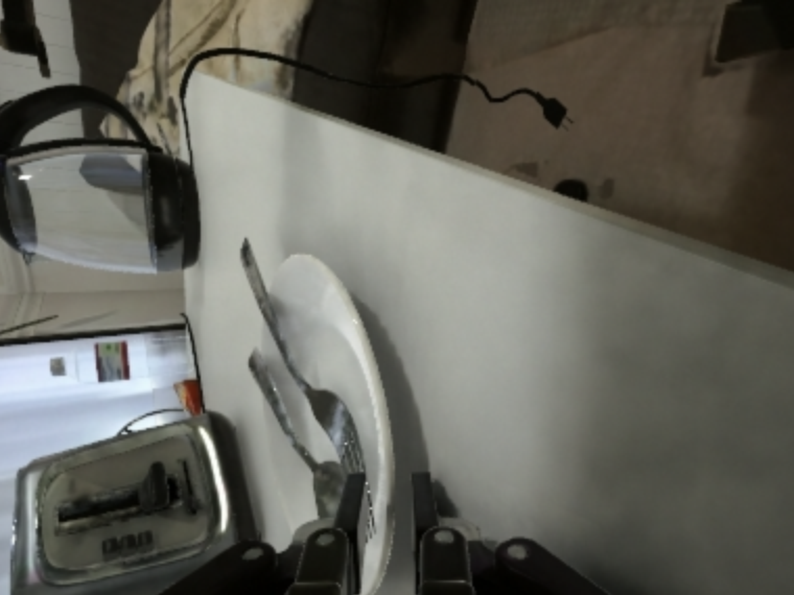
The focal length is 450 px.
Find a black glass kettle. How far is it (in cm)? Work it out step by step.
Position in the image: (34, 188)
Edge pixels: (76, 264), (87, 85)
Apparent span = √((87 - 76)² + (264 - 85)²) = 179 px
Physical span ≈ 21.4 cm
Depth = focal length · physical span / apparent span = 450 · 21.4 / 179 = 53.8 cm
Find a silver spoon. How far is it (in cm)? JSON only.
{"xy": [322, 483], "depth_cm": 24.2}
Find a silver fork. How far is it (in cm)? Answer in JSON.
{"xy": [333, 410], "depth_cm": 22.8}
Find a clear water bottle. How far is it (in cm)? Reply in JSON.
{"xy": [145, 355], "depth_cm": 72.1}
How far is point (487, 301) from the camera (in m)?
0.135
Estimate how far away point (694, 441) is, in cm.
8.8
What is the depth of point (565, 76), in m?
0.964
